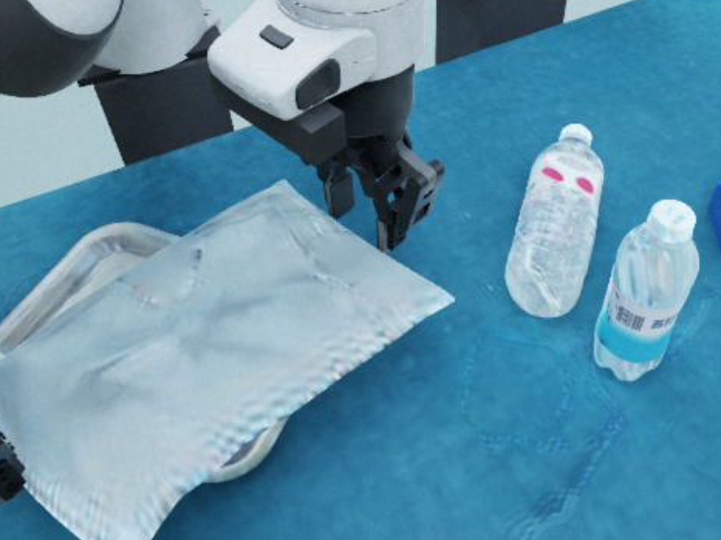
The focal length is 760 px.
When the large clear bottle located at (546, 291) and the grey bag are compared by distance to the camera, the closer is the grey bag.
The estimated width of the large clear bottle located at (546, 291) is 6.9 cm.
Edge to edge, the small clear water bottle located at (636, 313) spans 5.3 cm.
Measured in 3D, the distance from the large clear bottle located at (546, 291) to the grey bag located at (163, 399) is 31.2 cm.
